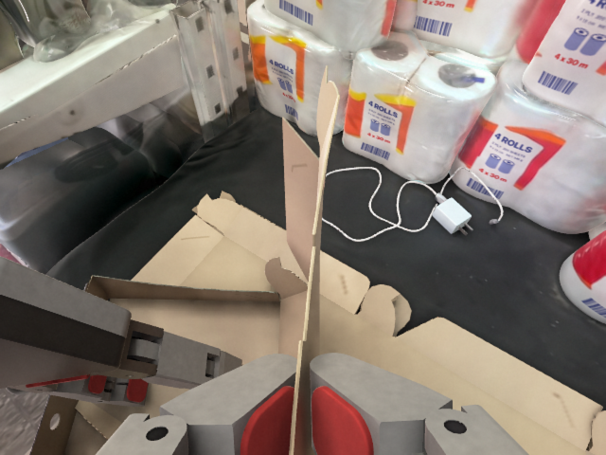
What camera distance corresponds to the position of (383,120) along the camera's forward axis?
22.32 inches

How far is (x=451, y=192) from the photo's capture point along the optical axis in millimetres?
622

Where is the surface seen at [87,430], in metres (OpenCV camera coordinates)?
(-0.243, 0.229, 0.410)

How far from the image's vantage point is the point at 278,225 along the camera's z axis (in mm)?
586

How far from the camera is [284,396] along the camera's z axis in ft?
0.413

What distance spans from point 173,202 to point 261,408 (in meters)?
0.526

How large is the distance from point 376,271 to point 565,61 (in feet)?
1.110

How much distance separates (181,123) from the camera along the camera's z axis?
739 mm

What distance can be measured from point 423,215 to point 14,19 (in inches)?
24.05

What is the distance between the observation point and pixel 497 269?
0.545m

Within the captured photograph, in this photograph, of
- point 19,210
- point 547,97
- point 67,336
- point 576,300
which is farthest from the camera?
point 19,210

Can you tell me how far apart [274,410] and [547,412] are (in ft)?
1.487

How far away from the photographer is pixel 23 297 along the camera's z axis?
0.204 meters

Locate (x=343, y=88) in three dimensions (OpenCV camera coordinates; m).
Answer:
(0.067, -0.231, 0.606)

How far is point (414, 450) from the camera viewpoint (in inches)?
4.28

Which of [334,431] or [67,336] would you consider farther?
[67,336]

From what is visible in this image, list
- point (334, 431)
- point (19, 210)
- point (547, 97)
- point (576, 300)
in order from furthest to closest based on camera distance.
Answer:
1. point (19, 210)
2. point (576, 300)
3. point (547, 97)
4. point (334, 431)

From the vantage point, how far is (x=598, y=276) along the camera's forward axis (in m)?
0.462

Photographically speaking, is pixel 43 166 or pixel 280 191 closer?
pixel 280 191

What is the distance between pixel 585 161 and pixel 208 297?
0.516 meters

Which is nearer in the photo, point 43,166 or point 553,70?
point 553,70

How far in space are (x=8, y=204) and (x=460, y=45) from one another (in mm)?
820

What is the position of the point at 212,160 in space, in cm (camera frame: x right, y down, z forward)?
(-15.9, -11.7, 63.8)
